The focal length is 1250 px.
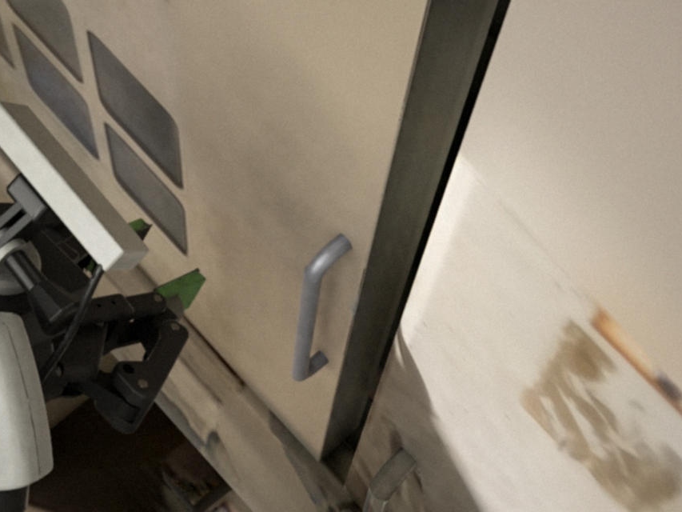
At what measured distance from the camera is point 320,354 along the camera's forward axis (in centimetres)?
81.3

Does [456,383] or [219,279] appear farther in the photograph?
[219,279]

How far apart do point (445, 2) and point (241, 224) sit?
351mm

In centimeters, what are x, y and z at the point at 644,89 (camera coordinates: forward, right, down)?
(36.4, 8.8, -4.8)

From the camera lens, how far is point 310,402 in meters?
0.927

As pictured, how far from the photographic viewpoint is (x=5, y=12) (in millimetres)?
884

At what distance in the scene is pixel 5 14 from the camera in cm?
88.5

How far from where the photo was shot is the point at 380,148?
535mm

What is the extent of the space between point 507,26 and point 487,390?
0.872 ft

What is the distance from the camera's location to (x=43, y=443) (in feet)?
1.524

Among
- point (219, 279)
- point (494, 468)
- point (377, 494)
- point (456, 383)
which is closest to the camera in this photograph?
point (456, 383)

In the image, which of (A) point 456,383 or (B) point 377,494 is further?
(B) point 377,494

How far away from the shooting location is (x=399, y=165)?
55.0 cm

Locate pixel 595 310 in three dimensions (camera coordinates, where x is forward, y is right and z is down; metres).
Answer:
(0.478, 0.097, 0.021)

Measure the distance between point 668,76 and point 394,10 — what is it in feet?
0.416

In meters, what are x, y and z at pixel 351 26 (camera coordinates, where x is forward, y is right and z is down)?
(0.482, 0.004, -0.089)

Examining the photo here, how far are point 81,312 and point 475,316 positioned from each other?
0.186 m

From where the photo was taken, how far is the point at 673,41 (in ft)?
1.116

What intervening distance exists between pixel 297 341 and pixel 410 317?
0.114m

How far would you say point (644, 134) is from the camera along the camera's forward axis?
0.379m

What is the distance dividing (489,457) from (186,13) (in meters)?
0.288

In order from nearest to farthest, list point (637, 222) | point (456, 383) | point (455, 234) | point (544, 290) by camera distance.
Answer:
1. point (637, 222)
2. point (544, 290)
3. point (455, 234)
4. point (456, 383)

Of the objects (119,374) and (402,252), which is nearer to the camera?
(119,374)
